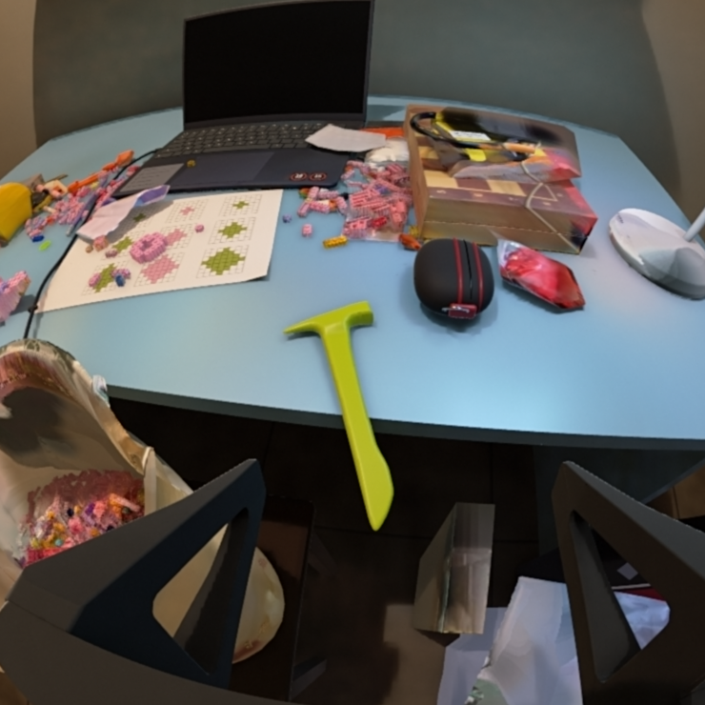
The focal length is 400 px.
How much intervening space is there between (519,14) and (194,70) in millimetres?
601

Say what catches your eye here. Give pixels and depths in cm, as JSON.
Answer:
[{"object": "yellow green hammer", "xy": [332, 320], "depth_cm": 29.5}, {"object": "box", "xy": [516, 159], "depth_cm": 35.8}, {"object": "desk lamp", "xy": [694, 271], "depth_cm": 31.6}, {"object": "dark laptop", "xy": [272, 80], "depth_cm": 55.3}]

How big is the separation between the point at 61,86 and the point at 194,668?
1.273 m

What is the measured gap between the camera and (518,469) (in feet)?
3.178

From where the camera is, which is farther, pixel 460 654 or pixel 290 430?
pixel 290 430

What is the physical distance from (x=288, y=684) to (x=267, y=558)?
0.151m

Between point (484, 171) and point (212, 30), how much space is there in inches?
21.73

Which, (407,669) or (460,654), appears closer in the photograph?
(460,654)

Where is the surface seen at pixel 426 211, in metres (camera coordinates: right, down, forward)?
(0.064, -0.128, 0.343)

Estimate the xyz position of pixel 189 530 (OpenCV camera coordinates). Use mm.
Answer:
(-35, 36, 74)

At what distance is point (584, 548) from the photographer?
84 mm

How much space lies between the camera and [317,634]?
0.745 m

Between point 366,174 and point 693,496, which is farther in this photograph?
point 693,496

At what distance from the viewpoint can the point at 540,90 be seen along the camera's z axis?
63.9cm

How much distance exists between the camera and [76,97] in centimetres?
75.0

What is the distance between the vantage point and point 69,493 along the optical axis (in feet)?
1.287

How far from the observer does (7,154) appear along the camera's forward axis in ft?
2.876

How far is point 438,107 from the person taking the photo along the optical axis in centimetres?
51.2
